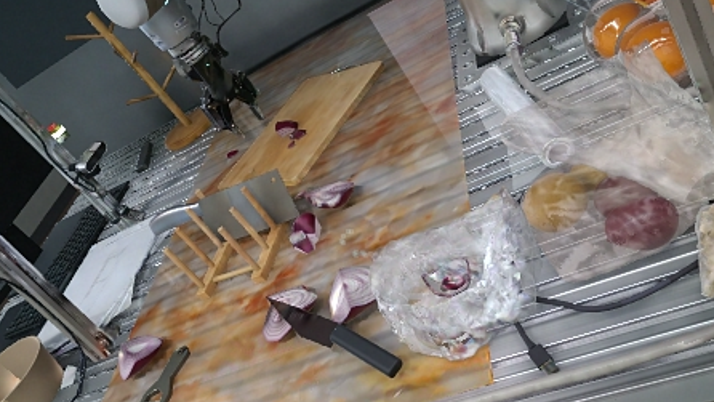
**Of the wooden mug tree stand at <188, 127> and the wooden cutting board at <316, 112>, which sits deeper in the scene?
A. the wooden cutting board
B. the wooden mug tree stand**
B. the wooden mug tree stand

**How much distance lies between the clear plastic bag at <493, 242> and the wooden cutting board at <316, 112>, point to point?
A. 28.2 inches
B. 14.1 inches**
A. 28.2 inches

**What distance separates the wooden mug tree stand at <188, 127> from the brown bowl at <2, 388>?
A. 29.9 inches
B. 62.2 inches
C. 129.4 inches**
A. 29.9 inches

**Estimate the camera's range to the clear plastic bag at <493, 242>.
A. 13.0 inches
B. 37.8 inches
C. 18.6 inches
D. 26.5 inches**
D. 26.5 inches

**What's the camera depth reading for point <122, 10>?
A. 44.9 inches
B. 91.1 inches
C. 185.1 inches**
A. 44.9 inches

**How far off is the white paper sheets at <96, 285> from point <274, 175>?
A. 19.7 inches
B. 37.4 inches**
A. 19.7 inches

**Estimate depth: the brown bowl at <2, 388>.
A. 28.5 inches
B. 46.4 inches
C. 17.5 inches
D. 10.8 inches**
B. 46.4 inches

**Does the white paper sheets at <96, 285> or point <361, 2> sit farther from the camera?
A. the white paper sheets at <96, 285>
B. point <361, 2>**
B. point <361, 2>

